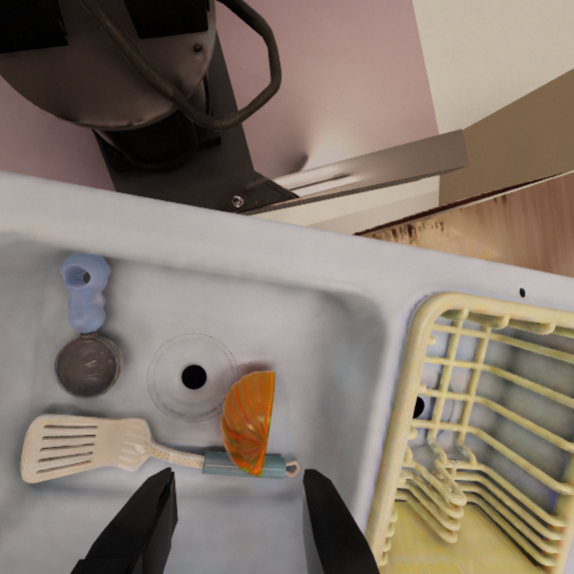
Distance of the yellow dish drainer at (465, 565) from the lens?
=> Maybe 6.7 inches.
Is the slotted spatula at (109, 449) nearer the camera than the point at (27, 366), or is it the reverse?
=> The nearer one is the point at (27, 366).
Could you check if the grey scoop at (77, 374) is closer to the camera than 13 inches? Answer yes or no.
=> yes
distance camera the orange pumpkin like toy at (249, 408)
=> Roughly 5.9 inches from the viewpoint.
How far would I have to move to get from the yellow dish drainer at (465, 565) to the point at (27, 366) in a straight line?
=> It comes to 11.4 inches.
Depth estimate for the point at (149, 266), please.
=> It's 6.4 inches away.
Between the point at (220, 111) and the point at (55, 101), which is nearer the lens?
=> It's the point at (55, 101).
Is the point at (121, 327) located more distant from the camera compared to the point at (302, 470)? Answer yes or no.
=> no
